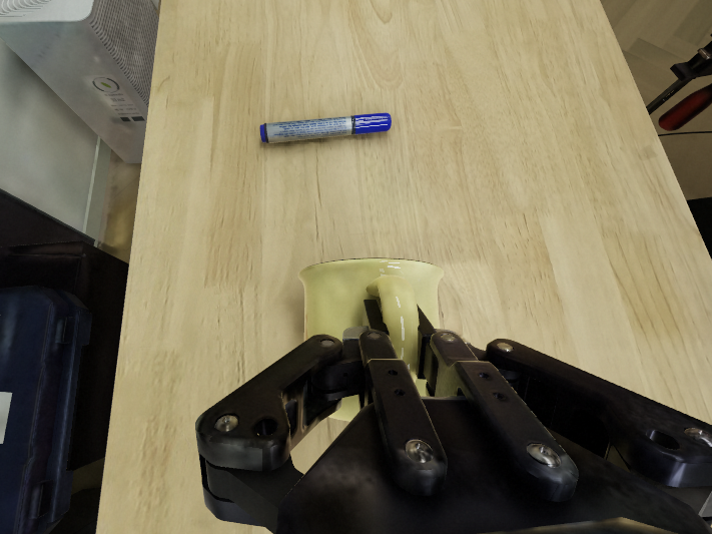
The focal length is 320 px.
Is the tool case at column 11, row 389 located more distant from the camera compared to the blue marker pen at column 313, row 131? yes
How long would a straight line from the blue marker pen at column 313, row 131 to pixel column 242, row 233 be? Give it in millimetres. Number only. 120
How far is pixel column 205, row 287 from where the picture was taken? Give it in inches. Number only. 10.5
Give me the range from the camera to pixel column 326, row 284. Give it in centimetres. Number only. 18.8
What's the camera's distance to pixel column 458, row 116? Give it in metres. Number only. 0.346
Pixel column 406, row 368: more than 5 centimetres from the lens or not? yes
